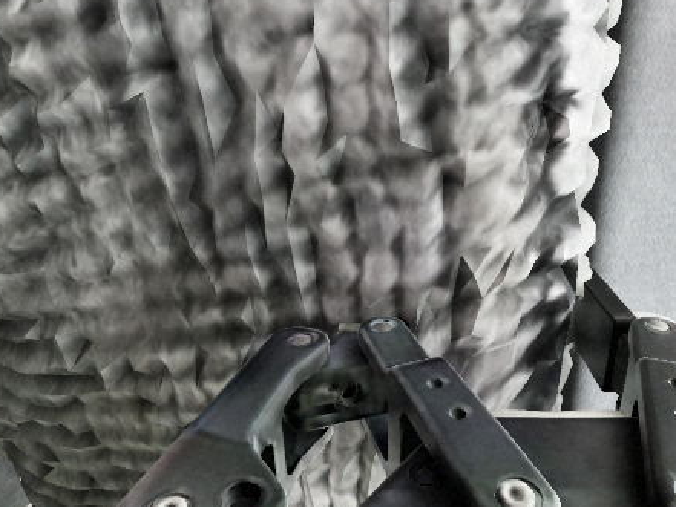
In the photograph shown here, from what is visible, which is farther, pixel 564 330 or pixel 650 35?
pixel 650 35

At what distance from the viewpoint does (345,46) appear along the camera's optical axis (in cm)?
11.6

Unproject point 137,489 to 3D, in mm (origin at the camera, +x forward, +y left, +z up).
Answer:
(81, 29, -35)

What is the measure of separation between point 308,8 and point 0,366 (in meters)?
0.162

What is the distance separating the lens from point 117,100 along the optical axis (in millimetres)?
128

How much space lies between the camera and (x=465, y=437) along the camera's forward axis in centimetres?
8.0

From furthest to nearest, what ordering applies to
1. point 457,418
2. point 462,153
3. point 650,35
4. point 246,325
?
point 650,35 → point 246,325 → point 462,153 → point 457,418

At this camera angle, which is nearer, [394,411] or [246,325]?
[394,411]

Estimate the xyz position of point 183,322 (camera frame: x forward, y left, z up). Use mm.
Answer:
(149, 42, -19)

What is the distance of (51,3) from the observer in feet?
0.395

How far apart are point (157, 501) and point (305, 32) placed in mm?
95

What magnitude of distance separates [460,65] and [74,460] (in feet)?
0.570

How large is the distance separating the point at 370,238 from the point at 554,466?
0.066 m

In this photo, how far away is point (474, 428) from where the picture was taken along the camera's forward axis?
0.268ft

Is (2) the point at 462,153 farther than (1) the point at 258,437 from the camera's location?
Yes

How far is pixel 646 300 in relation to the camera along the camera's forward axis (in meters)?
0.347

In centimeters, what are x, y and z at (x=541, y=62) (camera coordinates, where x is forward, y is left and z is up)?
(11.9, -4.9, 4.6)

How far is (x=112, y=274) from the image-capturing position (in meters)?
0.151

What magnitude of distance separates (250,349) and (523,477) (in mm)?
87

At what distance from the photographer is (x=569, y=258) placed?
13.8cm

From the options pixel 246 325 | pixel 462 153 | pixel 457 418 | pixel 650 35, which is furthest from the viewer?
pixel 650 35

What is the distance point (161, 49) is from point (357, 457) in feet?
0.368

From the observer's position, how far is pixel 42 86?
0.429 ft
